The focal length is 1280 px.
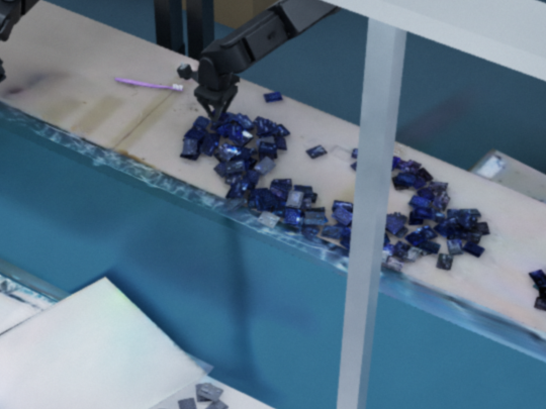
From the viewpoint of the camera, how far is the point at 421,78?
4.404 meters

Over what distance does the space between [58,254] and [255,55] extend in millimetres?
624

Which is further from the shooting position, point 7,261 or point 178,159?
point 178,159

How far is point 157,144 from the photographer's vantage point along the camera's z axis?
307.1 cm

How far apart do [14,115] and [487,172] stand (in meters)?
1.186

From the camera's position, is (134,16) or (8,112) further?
(134,16)

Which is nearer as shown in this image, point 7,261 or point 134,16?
point 7,261

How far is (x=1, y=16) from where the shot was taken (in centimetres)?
299.3

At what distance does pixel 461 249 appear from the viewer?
9.289ft

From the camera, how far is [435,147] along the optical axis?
4154 mm

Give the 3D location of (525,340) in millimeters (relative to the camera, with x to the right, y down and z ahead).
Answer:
(528, 286, 2662)

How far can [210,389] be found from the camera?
2.547m

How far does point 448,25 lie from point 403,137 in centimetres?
284.0

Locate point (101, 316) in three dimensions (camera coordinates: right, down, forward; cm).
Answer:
(-36.0, 23.6, 269.1)

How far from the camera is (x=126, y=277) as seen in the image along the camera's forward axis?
109.42 inches

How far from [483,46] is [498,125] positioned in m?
2.935

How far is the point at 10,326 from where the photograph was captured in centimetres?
267.2
